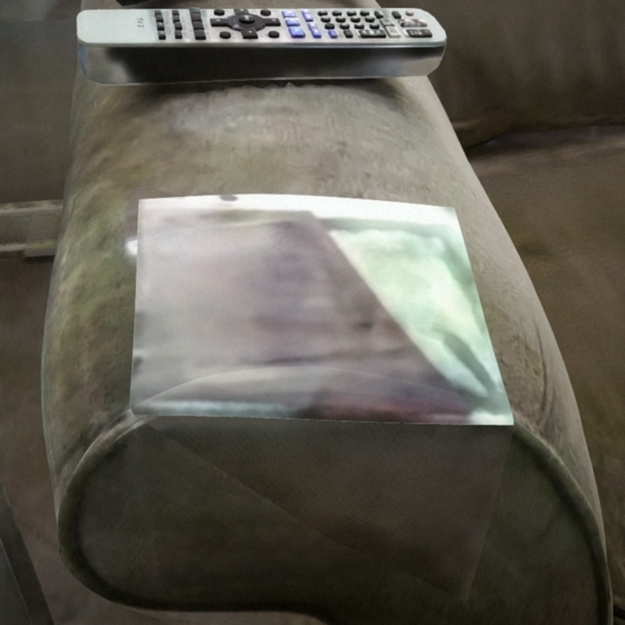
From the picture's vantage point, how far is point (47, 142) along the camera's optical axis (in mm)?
1434

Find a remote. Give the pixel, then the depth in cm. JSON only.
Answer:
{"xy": [103, 51], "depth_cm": 44.3}

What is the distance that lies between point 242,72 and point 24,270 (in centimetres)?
112.7

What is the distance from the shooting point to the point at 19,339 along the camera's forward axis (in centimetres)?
135.2

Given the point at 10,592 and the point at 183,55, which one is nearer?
the point at 10,592

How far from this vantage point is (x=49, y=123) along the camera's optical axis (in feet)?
4.632

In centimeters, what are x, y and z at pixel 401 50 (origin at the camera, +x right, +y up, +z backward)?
(5.0, 14.7, -47.5)

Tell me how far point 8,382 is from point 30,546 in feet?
1.004

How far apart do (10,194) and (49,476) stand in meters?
0.576

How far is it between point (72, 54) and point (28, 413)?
57.1 cm

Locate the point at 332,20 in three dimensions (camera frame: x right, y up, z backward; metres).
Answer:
(0.012, 0.169, -0.489)

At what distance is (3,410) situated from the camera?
1.235m

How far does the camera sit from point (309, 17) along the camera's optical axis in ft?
1.589

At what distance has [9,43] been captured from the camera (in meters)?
1.317

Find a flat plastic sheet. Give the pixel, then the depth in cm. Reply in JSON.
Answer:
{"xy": [335, 394], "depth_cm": 31.0}

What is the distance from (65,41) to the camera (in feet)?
4.356

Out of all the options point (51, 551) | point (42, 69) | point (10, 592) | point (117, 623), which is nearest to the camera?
point (10, 592)

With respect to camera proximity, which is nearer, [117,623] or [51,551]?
[117,623]

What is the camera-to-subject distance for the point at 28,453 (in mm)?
1175
